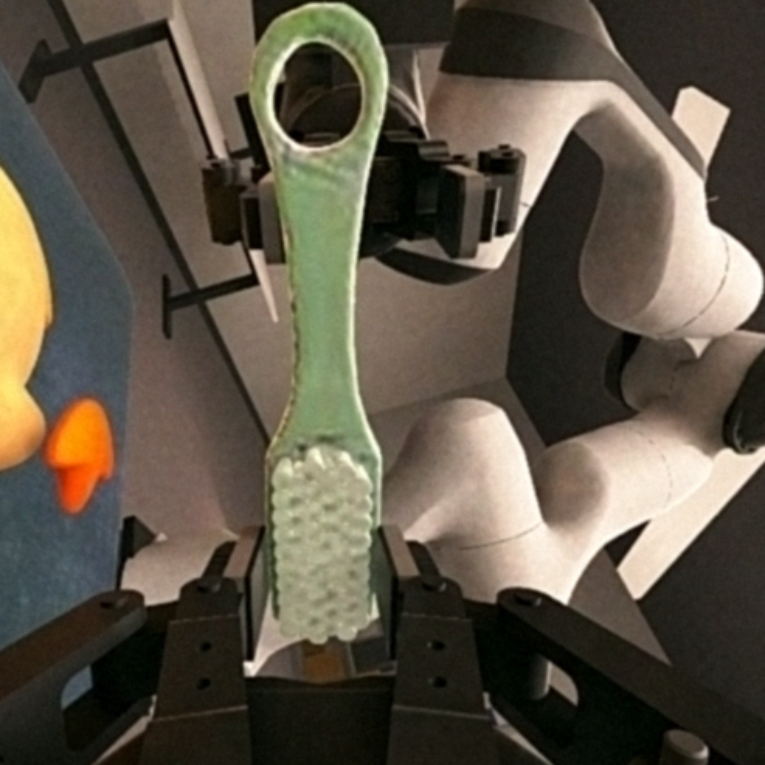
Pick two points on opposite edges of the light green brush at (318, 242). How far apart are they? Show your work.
Actual size ~ 15.2 cm
Edges: (318, 3), (318, 643)
Size in pixels = 643 - 3 = 640 px
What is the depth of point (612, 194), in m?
0.440
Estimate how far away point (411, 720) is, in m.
0.062
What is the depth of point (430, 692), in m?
0.071
